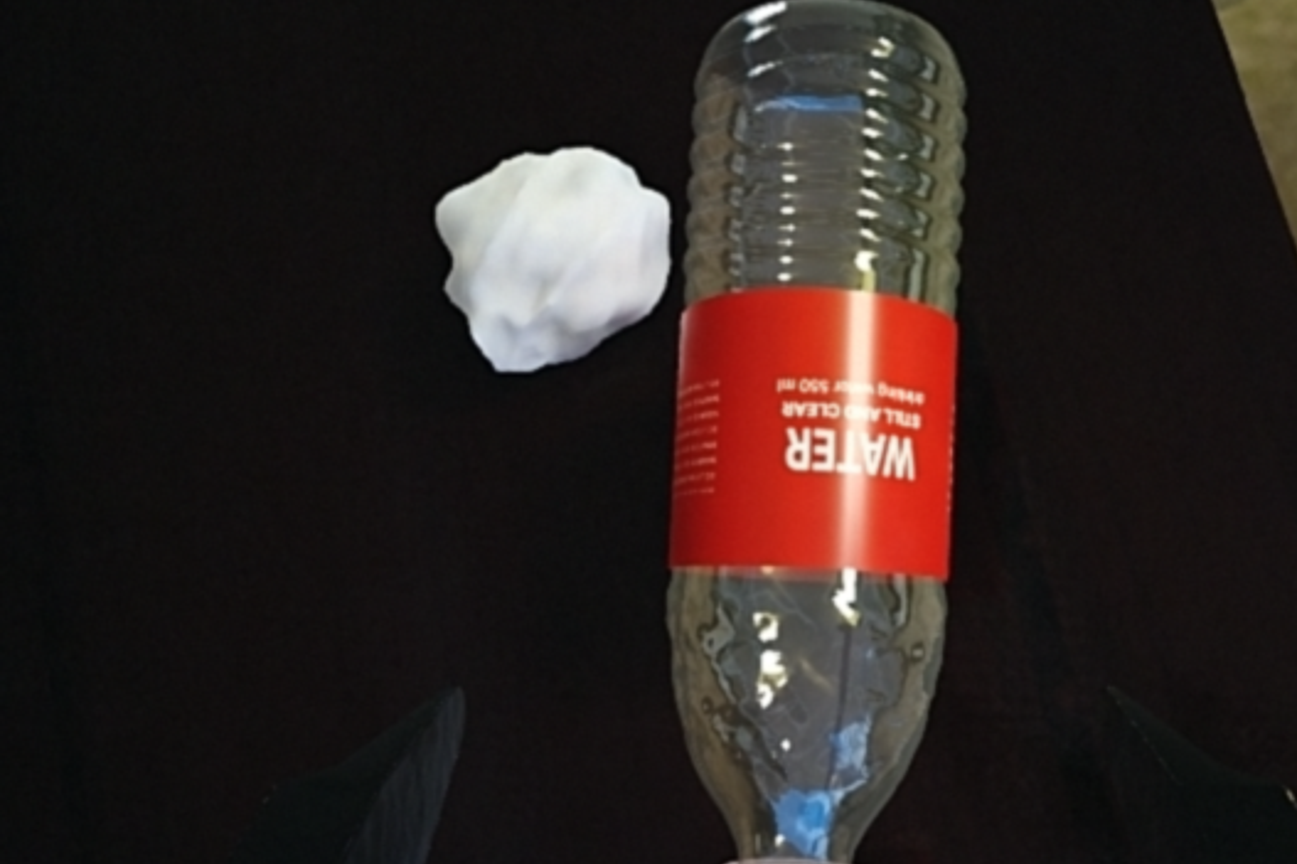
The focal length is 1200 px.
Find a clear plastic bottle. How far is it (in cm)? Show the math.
Position in the image: (835, 530)
Opposite edges: (674, 440), (952, 453)
Size in the image = √((952 - 674)² + (453 - 440)²) = 278 px
True size ≈ 5.9 cm
Depth = focal length · true size / size in the image = 1200 · 5.9 / 278 = 25.5 cm
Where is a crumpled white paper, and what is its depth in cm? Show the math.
Position in the image: (594, 225)
Opposite edges: (460, 307), (656, 192)
Size in the image = √((656 - 460)² + (307 - 192)²) = 227 px
True size ≈ 5.7 cm
Depth = focal length · true size / size in the image = 1200 · 5.7 / 227 = 30.1 cm
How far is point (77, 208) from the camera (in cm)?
40.1
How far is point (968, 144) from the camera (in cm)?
29.5
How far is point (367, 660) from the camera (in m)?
0.34
